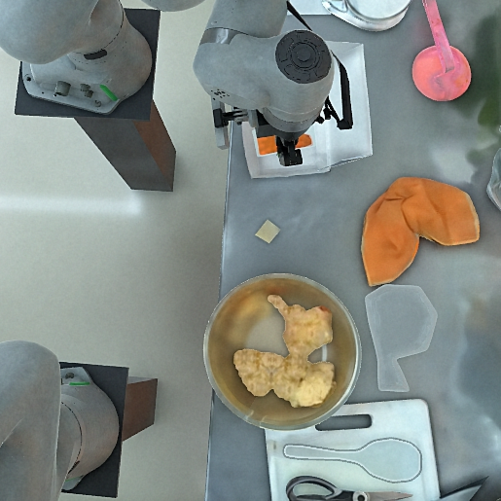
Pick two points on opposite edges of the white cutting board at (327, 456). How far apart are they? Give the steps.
True size ≈ 25.3 cm
Endpoints: (267, 462), (433, 448)
Size in pixels = √((433 − 267)² + (462 − 448)²) = 167 px
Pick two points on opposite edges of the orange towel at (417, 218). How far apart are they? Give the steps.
True size ≈ 18.6 cm
Endpoints: (360, 246), (468, 194)
Size in pixels = √((468 − 360)² + (246 − 194)²) = 120 px
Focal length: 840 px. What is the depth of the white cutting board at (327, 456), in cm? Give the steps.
Distance = focal length × true size ÷ size in pixels = 840 × 25.3 ÷ 167 = 127.3 cm
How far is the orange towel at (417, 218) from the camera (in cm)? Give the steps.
Distance = focal length × true size ÷ size in pixels = 840 × 18.6 ÷ 120 = 130.2 cm
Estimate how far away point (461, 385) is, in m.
1.299
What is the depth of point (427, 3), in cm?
136.5
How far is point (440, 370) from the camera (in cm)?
130.7
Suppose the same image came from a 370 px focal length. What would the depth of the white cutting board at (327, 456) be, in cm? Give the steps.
Distance = focal length × true size ÷ size in pixels = 370 × 25.3 ÷ 167 = 56.1 cm
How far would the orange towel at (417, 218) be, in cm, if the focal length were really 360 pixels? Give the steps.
Distance = focal length × true size ÷ size in pixels = 360 × 18.6 ÷ 120 = 55.8 cm
